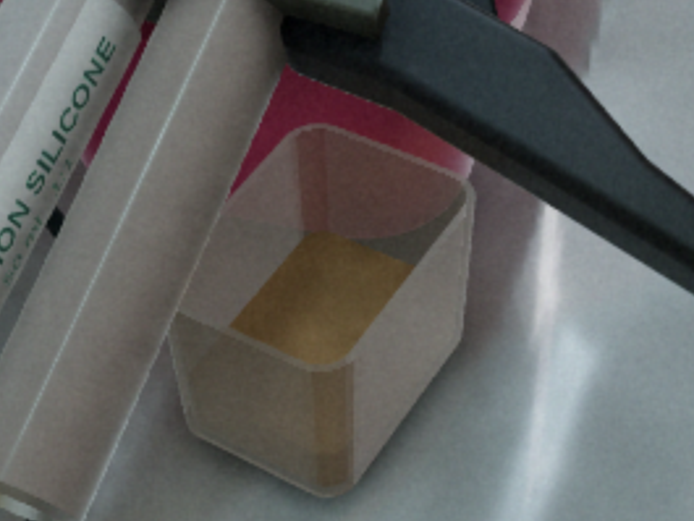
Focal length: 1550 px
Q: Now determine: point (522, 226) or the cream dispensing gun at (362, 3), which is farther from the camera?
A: It's point (522, 226).
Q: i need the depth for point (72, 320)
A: 23.1 centimeters, roughly.
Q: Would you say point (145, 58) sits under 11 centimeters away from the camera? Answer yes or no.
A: no
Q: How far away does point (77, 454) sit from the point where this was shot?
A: Depth: 22.8 centimeters.
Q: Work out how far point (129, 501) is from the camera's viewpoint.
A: 28.3 centimeters or so.
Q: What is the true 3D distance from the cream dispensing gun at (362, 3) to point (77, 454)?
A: ~8.3 centimeters
